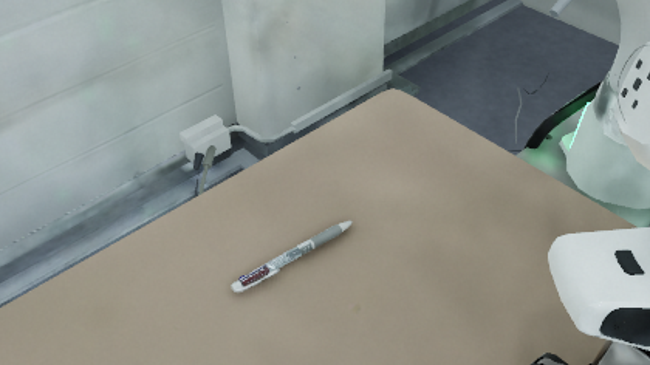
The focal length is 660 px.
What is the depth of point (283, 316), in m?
0.610
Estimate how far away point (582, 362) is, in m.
0.567
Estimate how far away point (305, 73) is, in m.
2.055
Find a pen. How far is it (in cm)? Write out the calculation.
Position in the image: (333, 231)
Edge pixels: (232, 289), (349, 225)
Size in pixels = √((349 − 232)² + (289 − 225)²) = 133 px
Actual size ≈ 13.9 cm
Distance = focal length × actual size / size in pixels = 660 × 13.9 / 133 = 69.0 cm
